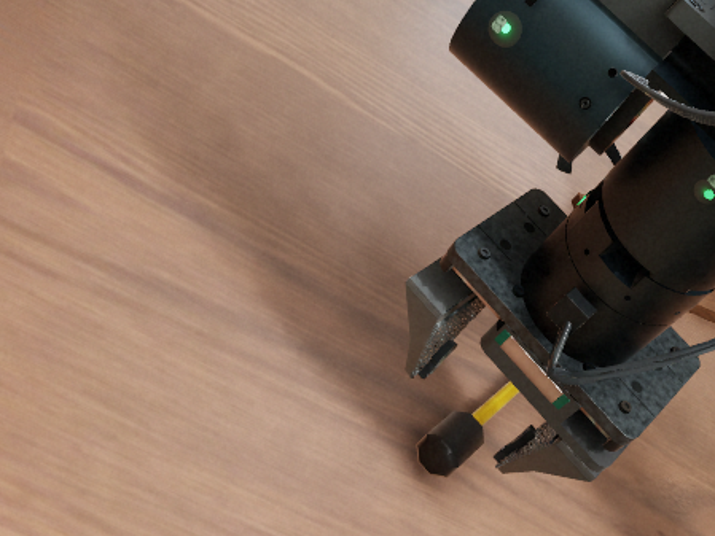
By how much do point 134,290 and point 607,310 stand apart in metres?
0.220

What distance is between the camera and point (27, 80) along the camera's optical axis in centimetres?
53.0

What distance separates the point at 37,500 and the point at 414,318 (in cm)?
16.4

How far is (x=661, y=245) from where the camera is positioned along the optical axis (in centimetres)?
33.4

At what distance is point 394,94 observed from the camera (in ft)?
2.412

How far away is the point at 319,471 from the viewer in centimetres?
45.3

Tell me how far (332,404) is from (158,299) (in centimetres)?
9.5

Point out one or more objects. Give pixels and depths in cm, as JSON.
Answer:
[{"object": "yellow rod", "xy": [445, 438], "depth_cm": 47.6}]

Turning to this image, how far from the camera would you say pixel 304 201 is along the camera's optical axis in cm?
58.7

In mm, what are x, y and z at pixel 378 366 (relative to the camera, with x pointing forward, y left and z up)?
(523, -11, -51)

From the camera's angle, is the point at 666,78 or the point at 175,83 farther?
the point at 175,83

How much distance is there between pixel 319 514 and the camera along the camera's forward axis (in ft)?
1.431

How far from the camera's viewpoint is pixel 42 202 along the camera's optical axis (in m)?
0.476

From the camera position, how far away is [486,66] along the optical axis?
34.3 centimetres

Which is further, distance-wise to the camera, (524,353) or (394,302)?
(394,302)

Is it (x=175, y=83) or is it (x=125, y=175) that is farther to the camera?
(x=175, y=83)

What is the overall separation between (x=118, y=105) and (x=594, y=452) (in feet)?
1.043

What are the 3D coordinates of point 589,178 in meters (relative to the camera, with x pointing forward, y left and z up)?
(0.821, -0.189, 0.073)
